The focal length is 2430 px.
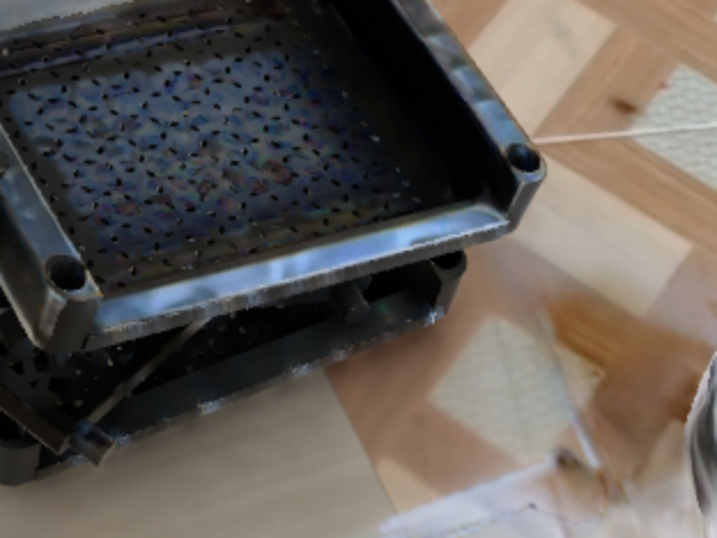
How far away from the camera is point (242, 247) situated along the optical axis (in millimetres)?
1534

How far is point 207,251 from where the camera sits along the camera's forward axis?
152.3 centimetres

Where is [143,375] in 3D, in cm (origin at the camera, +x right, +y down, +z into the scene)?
(-14.2, 7.1, 160.1)

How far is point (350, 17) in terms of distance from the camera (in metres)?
1.665

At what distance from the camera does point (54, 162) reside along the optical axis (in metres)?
1.532

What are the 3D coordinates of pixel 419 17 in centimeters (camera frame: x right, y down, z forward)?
(4.0, -16.7, 161.3)

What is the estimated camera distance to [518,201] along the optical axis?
1.555 metres

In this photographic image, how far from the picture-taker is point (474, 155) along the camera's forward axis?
5.180 ft

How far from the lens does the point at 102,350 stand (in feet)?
5.285

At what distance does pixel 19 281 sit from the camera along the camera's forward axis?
140.8 cm

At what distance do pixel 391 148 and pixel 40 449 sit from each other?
1.010 ft

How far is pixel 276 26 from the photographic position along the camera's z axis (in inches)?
65.79

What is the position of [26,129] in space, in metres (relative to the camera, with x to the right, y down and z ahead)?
(-0.212, -0.089, 1.542)
